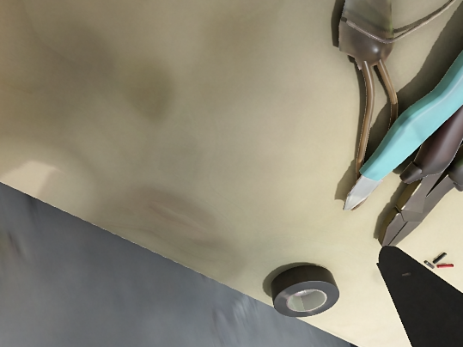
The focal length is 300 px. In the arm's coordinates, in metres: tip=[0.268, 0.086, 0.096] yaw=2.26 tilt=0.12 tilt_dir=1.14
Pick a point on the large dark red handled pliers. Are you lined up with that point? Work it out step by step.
Large dark red handled pliers: at (460, 166)
Going straight down, the gripper lands at: (187, 81)
Error right in the picture ≈ 0.189 m
Error up in the picture ≈ -0.057 m
Picture right, in the arm's axes = (cos(yaw), sin(yaw)) = (cos(2.26), sin(2.26)) = (-0.636, 0.772)
Picture up, in the arm's axes = (-sin(yaw), cos(yaw)) = (-0.772, -0.636)
Move = error right × picture right + error up × picture up = 0.189 × (-0.636, 0.772) + (-0.057) × (-0.772, -0.636) = (-0.076, 0.182) m
Goal = tip + move = (0.268, 0.086) + (-0.076, 0.182) = (0.192, 0.268) m
Distance to move = √((-0.076)² + 0.182²) = 0.197 m
Lined up (within 0.02 m)? 0.197 ≥ 0.02, so no
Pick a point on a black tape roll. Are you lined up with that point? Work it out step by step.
Black tape roll: at (289, 295)
Going straight down, the gripper lands at: (187, 81)
Error right in the picture ≈ 0.085 m
Error up in the picture ≈ -0.199 m
Picture right, in the arm's axes = (cos(yaw), sin(yaw)) = (cos(2.26), sin(2.26)) = (-0.636, 0.772)
Picture up, in the arm's axes = (-sin(yaw), cos(yaw)) = (-0.772, -0.636)
Move = error right × picture right + error up × picture up = 0.085 × (-0.636, 0.772) + (-0.199) × (-0.772, -0.636) = (0.100, 0.192) m
Goal = tip + move = (0.268, 0.086) + (0.100, 0.192) = (0.368, 0.278) m
Distance to move = √(0.100² + 0.192²) = 0.216 m
Lined up (within 0.02 m)? 0.216 ≥ 0.02, so no
